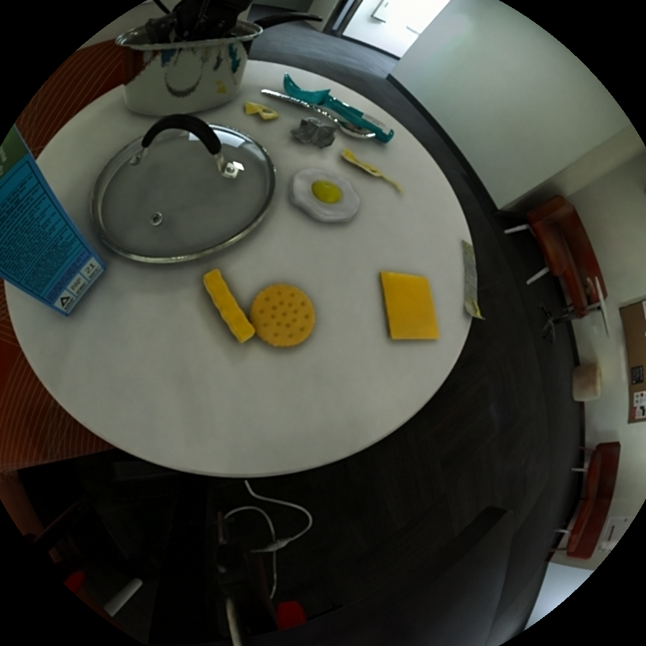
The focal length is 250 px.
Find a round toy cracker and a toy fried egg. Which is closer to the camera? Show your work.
Round toy cracker: pixel (290, 317), depth: about 18.1 cm
Toy fried egg: pixel (332, 201), depth: about 21.9 cm
Compare the depths: 18.1 < 21.9
Closer: round toy cracker
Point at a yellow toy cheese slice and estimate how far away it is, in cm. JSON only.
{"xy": [418, 305], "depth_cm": 23.5}
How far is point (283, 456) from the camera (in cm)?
15.9
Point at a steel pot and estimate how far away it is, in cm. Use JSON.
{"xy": [213, 80], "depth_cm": 16.6}
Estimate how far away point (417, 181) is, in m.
0.305
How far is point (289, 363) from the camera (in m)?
0.178
